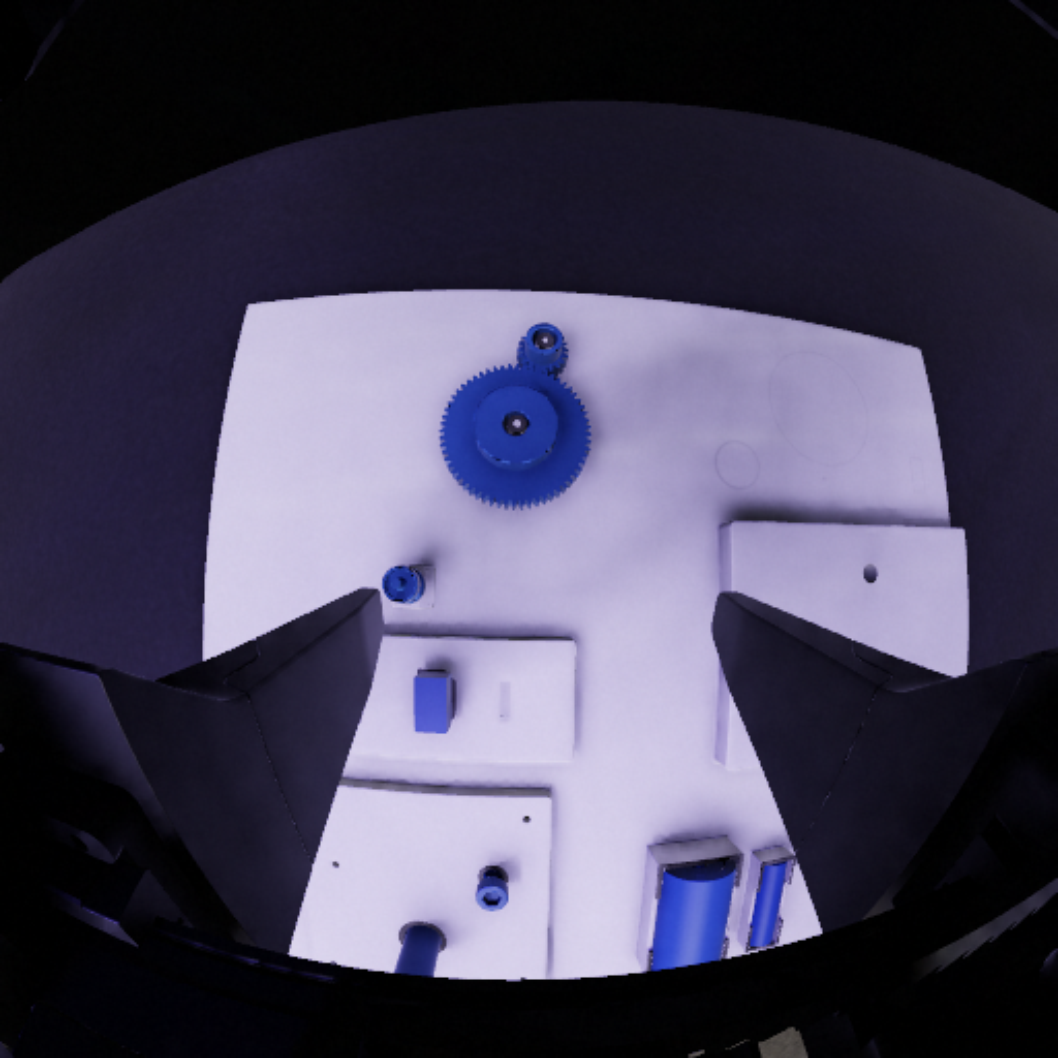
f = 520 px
- width of the small blue gear seen at (546, 356): 22 millimetres
- depth of the large blue cylinder seen at (687, 941): 161 millimetres
- depth of the thin blue rod seen at (769, 916): 179 millimetres
